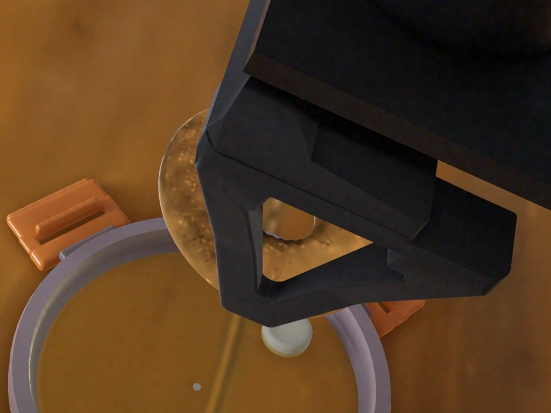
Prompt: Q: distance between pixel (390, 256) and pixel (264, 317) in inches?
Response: 2.3 in.

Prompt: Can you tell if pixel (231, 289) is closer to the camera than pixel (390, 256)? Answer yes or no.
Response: No.

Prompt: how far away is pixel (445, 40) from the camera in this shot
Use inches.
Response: 9.9 in.

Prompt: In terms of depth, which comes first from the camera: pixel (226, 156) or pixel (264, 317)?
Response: Pixel (226, 156).

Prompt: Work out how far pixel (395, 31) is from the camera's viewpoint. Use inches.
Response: 9.8 in.

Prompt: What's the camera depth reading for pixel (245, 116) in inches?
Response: 9.8 in.

